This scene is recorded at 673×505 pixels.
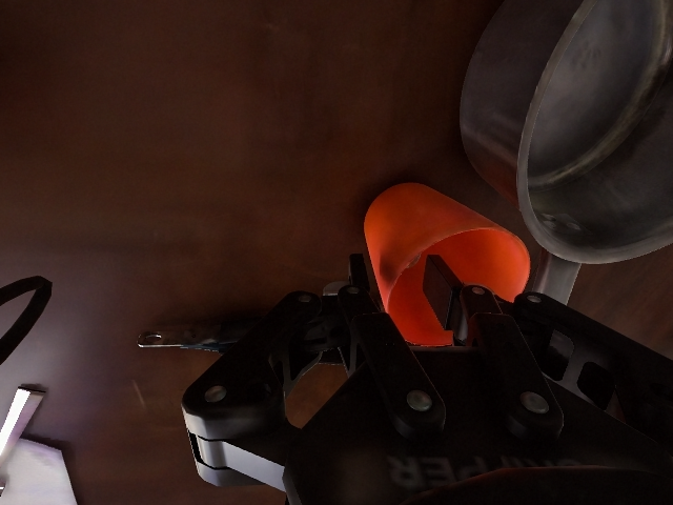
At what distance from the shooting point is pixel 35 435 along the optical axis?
0.287 meters

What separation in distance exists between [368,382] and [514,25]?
16.3 centimetres

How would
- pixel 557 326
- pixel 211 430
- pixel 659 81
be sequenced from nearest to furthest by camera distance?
pixel 211 430, pixel 557 326, pixel 659 81

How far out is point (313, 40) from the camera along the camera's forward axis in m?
0.168

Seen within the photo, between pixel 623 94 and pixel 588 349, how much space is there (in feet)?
0.645

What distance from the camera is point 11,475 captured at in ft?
1.007

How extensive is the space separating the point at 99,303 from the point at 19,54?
0.490ft

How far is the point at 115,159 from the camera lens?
0.181m

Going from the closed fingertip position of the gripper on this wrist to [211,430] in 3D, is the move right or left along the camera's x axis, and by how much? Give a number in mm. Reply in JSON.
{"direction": "left", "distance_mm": 59}

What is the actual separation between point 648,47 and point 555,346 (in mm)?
202

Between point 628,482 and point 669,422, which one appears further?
point 669,422

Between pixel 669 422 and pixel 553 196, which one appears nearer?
pixel 669 422

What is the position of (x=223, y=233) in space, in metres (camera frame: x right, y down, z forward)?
(-0.074, -0.013, 0.217)

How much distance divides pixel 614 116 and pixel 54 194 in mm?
346

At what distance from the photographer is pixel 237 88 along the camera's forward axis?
0.569ft

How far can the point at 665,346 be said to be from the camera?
1.352 ft

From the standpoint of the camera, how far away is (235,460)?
0.079 m

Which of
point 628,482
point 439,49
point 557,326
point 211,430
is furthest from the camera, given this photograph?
point 439,49

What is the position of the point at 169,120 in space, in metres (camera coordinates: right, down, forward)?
(-0.089, -0.070, 0.176)

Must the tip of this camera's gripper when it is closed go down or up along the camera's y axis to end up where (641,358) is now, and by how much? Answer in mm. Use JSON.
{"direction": "down", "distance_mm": 21}

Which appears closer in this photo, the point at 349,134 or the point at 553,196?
the point at 349,134

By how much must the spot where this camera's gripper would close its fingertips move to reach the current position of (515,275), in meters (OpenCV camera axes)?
(0.066, 0.003, 0.003)

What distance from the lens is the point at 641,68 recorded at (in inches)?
7.92

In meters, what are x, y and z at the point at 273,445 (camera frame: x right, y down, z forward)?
(-0.015, 0.045, 0.077)

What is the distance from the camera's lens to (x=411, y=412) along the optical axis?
0.070m

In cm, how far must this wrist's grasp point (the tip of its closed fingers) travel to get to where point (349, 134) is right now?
8.6

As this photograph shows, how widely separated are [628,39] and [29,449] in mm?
541
